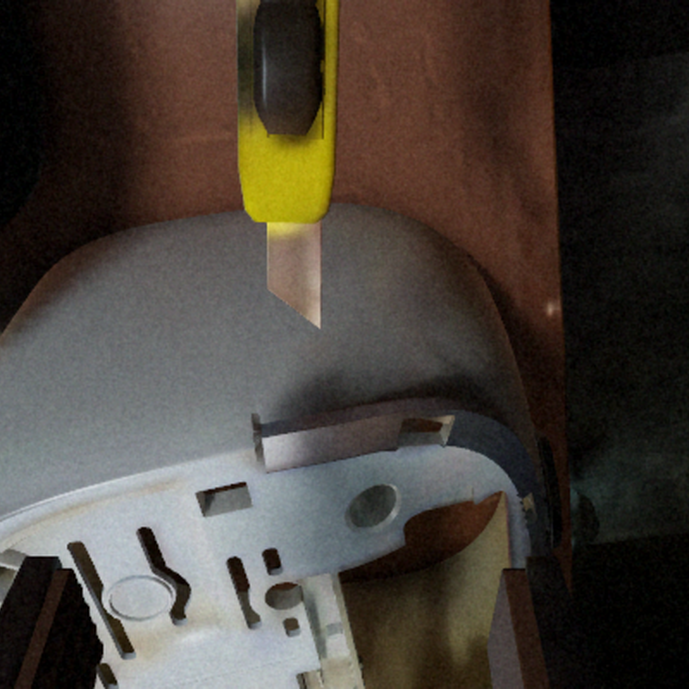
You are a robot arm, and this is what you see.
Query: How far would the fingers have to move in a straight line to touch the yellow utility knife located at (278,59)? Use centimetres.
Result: 8 centimetres
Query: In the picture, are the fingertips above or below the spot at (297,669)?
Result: above
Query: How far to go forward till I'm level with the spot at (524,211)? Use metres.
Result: 0.20 metres
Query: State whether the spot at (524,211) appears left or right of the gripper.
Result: right
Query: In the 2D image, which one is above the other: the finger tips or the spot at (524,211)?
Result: the spot at (524,211)
